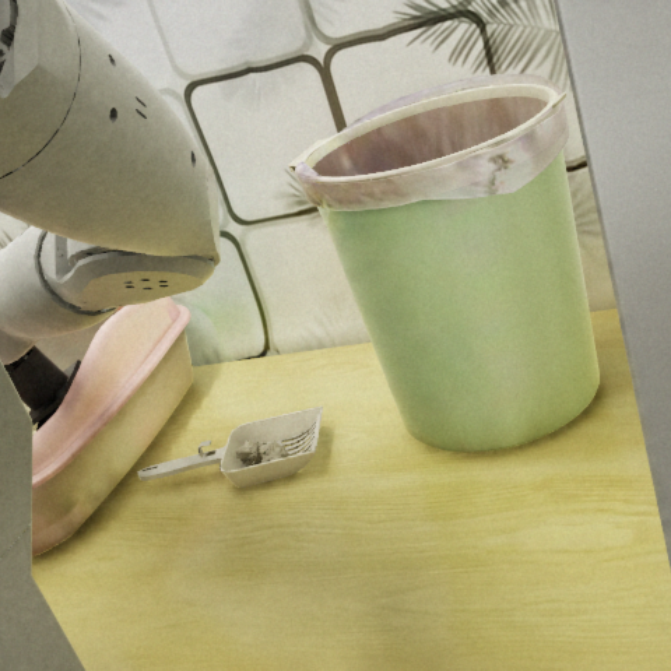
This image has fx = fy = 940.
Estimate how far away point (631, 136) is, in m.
0.374
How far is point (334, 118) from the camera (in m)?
1.133
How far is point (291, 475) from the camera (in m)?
1.020
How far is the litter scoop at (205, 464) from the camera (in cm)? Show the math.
True size ~ 21.0 cm
Edge pixels: (142, 480), (318, 436)
Apparent size = sqrt((318 - 142)**2 + (480 - 436)**2) = 181 px
Depth = focal length * true size / apparent size = 940 * 21.0 / 181 = 109.1 cm
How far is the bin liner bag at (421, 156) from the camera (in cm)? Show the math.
True size ~ 25.3 cm
Edge pixels: (296, 174), (568, 135)
Apparent size = sqrt((568 - 296)**2 + (174 - 135)**2) = 275 px
Depth = focal length * true size / apparent size = 940 * 25.3 / 275 = 86.5 cm
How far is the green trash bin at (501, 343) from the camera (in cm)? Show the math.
True size ~ 22.0 cm
Edge pixels: (369, 338), (585, 286)
Apparent size = sqrt((585 - 369)**2 + (338 - 286)**2) = 222 px
Depth = focal length * true size / apparent size = 940 * 22.0 / 222 = 93.2 cm
